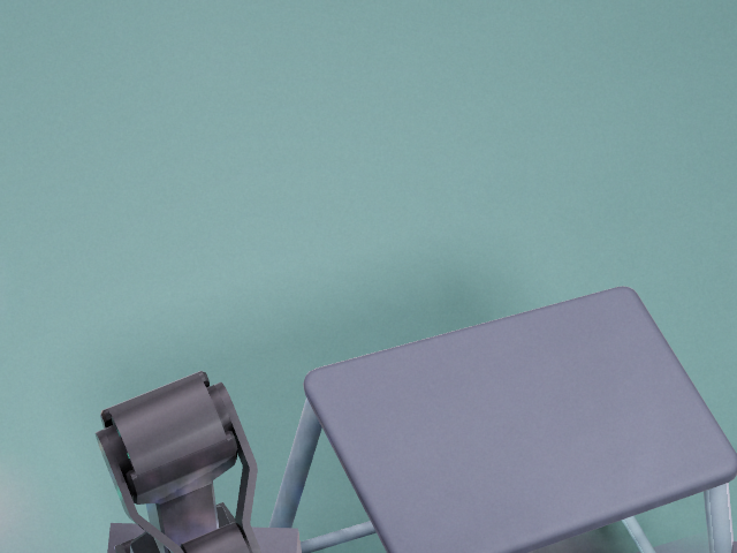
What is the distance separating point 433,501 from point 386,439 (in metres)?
0.07

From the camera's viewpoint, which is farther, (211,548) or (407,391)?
(407,391)

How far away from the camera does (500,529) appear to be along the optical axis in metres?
2.31

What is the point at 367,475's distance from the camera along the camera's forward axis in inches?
92.01

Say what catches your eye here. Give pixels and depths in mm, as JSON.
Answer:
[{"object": "stool", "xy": [527, 434], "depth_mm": 2350}]

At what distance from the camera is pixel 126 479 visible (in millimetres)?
1775

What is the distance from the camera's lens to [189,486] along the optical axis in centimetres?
182.1

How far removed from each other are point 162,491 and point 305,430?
643 mm

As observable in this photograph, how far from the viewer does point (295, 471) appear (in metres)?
2.49

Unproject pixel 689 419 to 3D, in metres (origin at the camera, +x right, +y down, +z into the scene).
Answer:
(0.257, 0.115, 2.350)

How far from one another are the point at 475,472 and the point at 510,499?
37 mm

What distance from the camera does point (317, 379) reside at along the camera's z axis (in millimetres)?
2384

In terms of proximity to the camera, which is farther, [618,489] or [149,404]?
[618,489]

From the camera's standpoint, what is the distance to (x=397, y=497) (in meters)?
2.33

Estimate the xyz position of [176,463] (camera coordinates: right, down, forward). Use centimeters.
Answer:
(-11.5, 11.2, 176.5)

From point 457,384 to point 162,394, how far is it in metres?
0.64

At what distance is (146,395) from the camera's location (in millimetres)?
1777

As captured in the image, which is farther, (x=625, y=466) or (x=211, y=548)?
(x=625, y=466)
